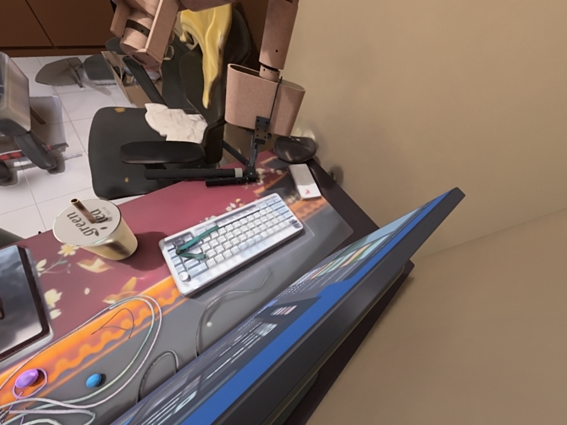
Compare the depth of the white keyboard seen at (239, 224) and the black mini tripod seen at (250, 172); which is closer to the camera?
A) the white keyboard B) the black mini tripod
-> A) the white keyboard
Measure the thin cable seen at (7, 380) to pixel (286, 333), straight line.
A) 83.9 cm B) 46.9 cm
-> B) 46.9 cm
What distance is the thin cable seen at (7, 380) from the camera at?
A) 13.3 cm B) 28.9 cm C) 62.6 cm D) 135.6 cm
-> B) 28.9 cm
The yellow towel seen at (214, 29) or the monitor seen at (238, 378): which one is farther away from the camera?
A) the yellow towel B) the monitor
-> A) the yellow towel
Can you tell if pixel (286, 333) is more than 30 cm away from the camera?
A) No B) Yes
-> A) No
